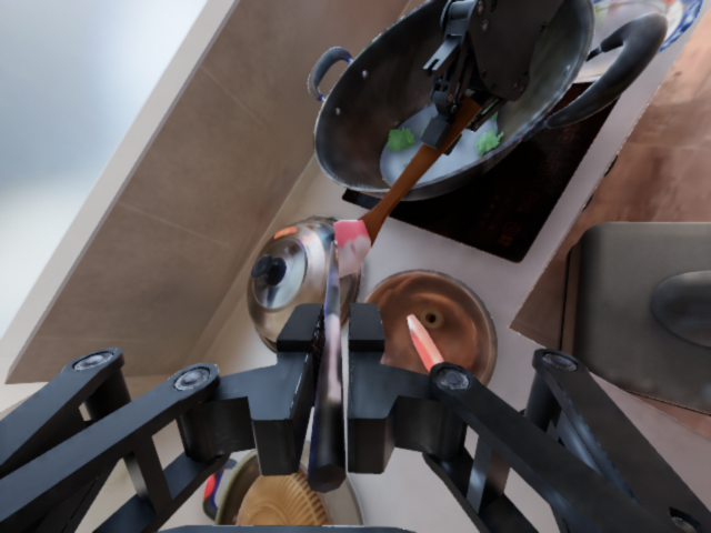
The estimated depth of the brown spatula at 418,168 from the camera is twenty centimetres.
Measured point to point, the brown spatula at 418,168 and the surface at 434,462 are twenty centimetres apart.
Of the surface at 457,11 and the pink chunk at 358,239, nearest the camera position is the surface at 457,11.
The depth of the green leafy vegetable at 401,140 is forty-six centimetres.
